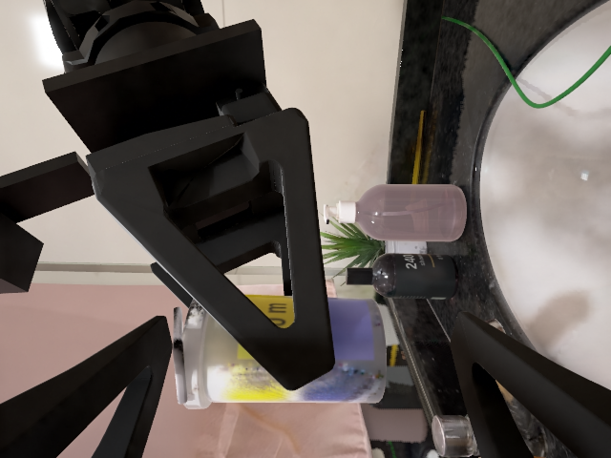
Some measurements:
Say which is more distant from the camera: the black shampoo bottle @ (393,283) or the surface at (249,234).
black shampoo bottle @ (393,283)
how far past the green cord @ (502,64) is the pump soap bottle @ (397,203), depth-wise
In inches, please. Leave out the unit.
3.2
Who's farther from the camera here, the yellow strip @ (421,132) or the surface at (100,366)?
yellow strip @ (421,132)
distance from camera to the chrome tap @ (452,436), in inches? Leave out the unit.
11.6
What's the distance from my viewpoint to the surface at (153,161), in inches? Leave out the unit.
4.1
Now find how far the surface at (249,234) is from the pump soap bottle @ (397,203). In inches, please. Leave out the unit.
12.4
